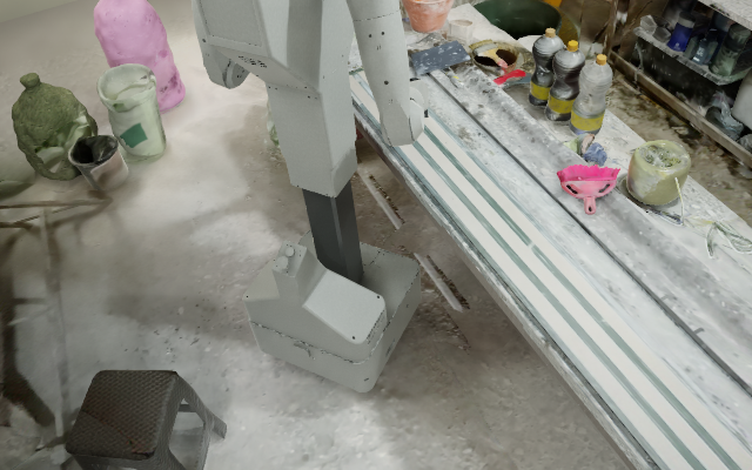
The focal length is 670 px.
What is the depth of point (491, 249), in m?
1.938
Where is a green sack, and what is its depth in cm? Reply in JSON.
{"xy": [47, 147], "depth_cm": 325.5}
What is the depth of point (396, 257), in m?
2.580
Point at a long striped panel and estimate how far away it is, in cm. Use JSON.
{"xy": [629, 351], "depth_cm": 167.2}
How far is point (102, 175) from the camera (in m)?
3.288
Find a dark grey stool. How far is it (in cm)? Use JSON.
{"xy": [103, 432], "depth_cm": 196.6}
